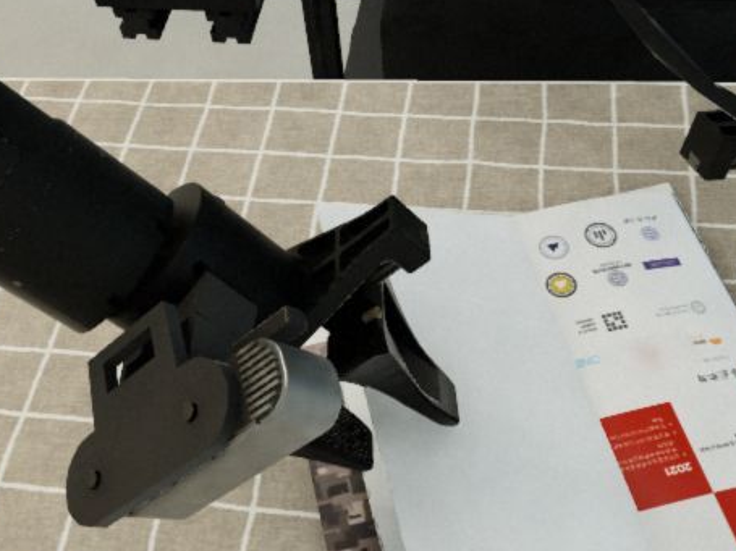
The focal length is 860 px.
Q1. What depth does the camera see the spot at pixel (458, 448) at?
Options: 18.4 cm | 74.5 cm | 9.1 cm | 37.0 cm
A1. 37.0 cm

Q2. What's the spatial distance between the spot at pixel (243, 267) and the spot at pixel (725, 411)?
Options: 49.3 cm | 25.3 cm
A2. 25.3 cm

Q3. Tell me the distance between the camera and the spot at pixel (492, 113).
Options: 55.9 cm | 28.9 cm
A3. 55.9 cm

